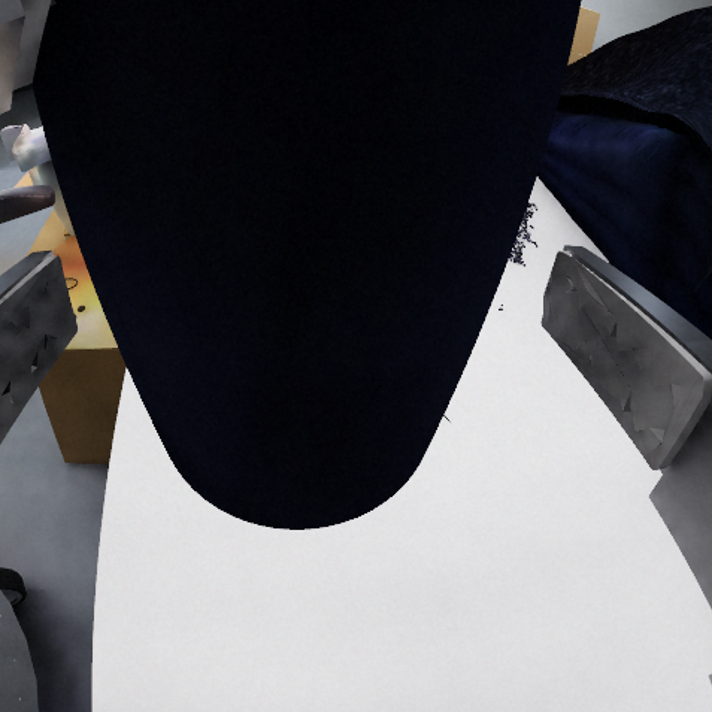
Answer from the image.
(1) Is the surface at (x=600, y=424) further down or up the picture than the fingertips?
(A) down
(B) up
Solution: A
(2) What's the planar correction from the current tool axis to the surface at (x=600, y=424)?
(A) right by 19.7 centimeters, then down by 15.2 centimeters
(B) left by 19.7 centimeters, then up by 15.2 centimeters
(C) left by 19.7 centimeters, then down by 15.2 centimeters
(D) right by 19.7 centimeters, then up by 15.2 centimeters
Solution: A
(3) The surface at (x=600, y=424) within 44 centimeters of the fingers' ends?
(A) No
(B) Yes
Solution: B
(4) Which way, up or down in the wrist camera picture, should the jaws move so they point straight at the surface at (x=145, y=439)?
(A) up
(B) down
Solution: B
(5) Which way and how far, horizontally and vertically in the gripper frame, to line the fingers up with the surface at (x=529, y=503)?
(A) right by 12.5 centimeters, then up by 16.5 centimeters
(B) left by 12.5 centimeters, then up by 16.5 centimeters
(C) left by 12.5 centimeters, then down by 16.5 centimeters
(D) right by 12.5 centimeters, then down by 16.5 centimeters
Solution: D
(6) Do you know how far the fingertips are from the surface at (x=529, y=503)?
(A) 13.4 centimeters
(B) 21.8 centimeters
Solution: B
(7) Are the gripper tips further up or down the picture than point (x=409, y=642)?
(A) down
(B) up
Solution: B
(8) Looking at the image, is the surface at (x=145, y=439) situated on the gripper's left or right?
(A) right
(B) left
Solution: B
